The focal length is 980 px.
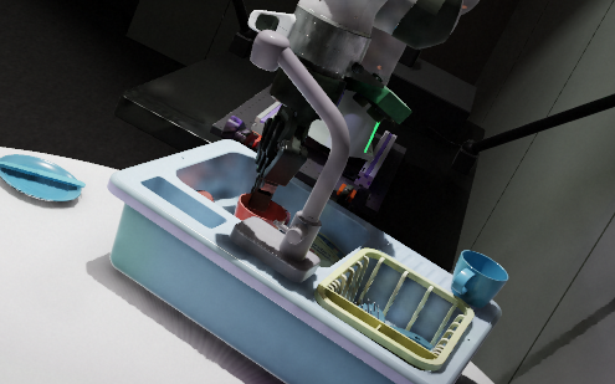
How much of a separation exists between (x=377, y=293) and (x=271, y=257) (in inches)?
7.54

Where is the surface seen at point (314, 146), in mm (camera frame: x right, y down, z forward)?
(13, -81, 1728)

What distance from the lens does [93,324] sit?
90.9 centimetres

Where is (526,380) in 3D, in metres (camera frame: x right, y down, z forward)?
(0.546, 0.471, 2.434)

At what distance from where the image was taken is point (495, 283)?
104.8 centimetres

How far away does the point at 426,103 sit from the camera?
2.222 m

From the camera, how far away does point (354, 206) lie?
1.516m

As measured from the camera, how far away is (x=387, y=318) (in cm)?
108.4

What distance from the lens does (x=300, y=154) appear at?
1.041 metres

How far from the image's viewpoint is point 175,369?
0.903 meters

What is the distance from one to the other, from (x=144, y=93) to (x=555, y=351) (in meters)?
1.237

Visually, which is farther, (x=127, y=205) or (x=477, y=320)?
(x=477, y=320)

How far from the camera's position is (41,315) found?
887 mm

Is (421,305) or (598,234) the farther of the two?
(598,234)

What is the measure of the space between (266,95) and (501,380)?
1.173m

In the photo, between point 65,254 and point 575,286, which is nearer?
point 65,254

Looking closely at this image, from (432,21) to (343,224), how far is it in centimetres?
25.5
